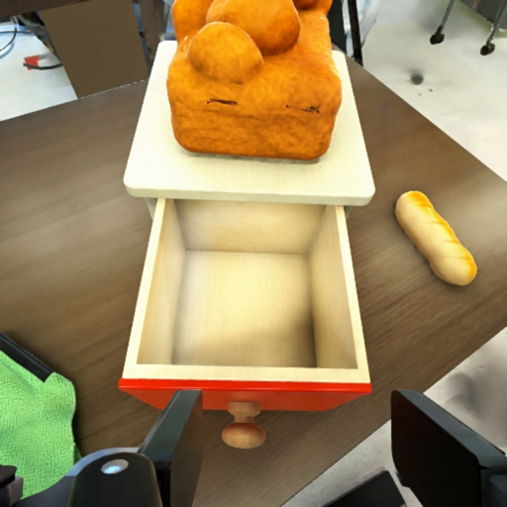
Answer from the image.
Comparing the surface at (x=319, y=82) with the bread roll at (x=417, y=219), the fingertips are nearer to the surface at (x=319, y=82).
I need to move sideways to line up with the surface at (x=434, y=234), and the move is 14.7 centimetres to the right.
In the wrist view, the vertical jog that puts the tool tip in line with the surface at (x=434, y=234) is 7.7 centimetres up.
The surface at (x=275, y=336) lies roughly 14.7 centimetres from the fingertips.
